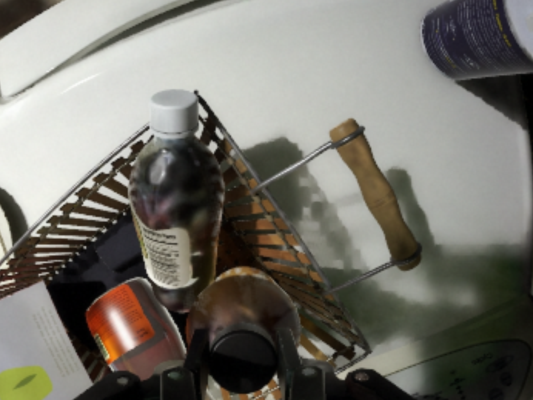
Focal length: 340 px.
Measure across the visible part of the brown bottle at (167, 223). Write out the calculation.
Real span ≈ 6.0 cm
Endpoints: (134, 223), (220, 223)
Span in pixels = 220 − 134 = 86 px
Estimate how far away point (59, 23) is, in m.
0.313
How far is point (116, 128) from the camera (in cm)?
31.0
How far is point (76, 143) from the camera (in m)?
0.314
